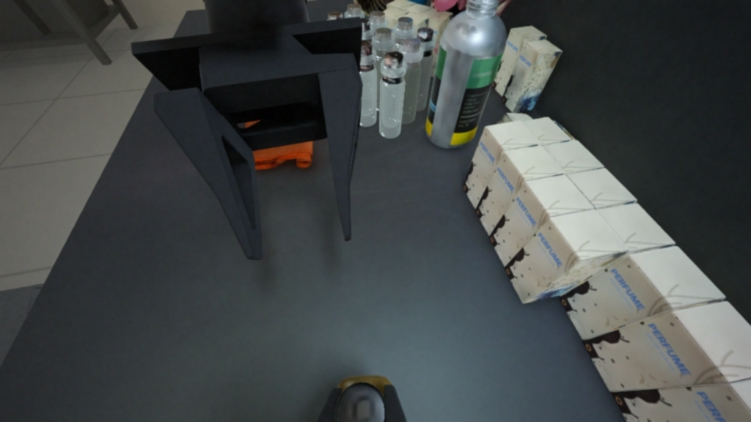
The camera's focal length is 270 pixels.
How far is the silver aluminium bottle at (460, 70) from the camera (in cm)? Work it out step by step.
True span ≈ 6.9 cm
Edge pixels: (436, 62), (493, 81)
Span in pixels = √((493 − 436)² + (81 − 62)²) = 60 px
Distance from the camera = focal length × true span ÷ span in pixels = 270 × 6.9 ÷ 60 = 31.1 cm
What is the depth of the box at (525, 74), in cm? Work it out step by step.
True span ≈ 5.2 cm
Edge pixels: (513, 68), (545, 84)
Span in pixels = √((545 − 513)² + (84 − 68)²) = 36 px
Distance from the camera = focal length × true span ÷ span in pixels = 270 × 5.2 ÷ 36 = 39.0 cm
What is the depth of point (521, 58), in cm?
38.9
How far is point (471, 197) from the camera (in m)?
0.320
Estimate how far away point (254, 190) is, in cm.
15.8
